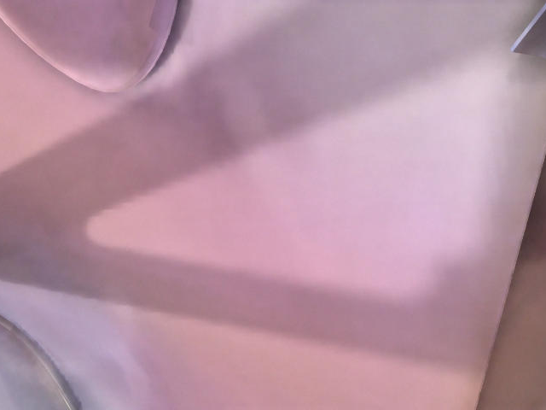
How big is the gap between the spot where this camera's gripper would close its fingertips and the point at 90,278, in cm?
2.8

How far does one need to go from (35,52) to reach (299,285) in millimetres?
45

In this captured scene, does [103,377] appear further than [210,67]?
Yes

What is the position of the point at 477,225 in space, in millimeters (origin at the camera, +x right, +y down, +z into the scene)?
(25, 2, 76)

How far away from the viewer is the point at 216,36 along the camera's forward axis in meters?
0.07

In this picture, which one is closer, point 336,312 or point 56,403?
point 336,312

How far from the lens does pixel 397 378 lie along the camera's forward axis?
92 millimetres

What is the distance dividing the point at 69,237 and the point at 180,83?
32mm

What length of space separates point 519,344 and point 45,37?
94 millimetres

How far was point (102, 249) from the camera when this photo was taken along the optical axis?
0.299 feet

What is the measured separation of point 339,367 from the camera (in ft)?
0.31

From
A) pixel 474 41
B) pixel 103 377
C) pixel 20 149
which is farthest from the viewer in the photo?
pixel 103 377

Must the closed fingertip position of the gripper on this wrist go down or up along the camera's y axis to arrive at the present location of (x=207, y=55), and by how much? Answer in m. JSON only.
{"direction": "up", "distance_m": 0.024}

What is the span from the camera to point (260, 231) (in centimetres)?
8.3

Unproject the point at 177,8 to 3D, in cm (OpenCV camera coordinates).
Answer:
(-1.1, -2.2, 7.0)

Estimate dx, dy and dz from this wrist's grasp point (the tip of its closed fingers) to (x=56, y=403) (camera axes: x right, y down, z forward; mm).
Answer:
(-38, 28, 15)

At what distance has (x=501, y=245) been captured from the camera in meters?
0.08

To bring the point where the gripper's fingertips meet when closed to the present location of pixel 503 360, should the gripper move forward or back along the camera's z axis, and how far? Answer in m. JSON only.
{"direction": "forward", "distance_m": 0.022}

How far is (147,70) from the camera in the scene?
0.07 meters

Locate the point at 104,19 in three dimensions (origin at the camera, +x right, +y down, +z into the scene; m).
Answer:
(-0.018, -0.020, 0.067)

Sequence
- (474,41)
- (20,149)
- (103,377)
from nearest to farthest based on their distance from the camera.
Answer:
(474,41) < (20,149) < (103,377)

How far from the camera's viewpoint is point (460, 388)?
9.0 centimetres

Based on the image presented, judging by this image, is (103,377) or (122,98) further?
(103,377)

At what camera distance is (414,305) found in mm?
84

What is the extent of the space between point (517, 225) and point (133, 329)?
59 millimetres

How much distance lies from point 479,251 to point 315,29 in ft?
0.11

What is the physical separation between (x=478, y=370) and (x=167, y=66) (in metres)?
0.06
